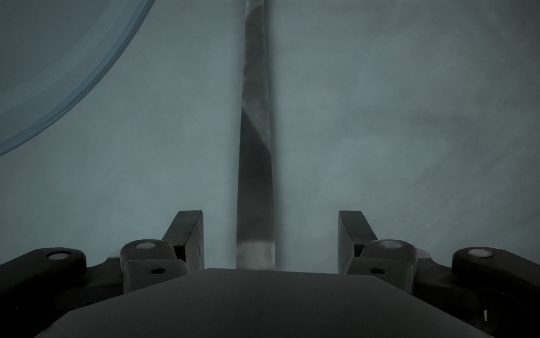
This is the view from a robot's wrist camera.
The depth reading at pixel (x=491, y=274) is 5.1 inches.
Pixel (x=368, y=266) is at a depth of 4.6 inches.
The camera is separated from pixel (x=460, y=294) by 5.3 inches.
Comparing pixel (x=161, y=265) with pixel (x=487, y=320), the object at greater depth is pixel (x=487, y=320).
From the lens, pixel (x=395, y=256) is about 5.3 inches away.
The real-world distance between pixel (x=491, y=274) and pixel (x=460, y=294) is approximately 0.4 inches.
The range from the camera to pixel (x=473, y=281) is 5.2 inches.
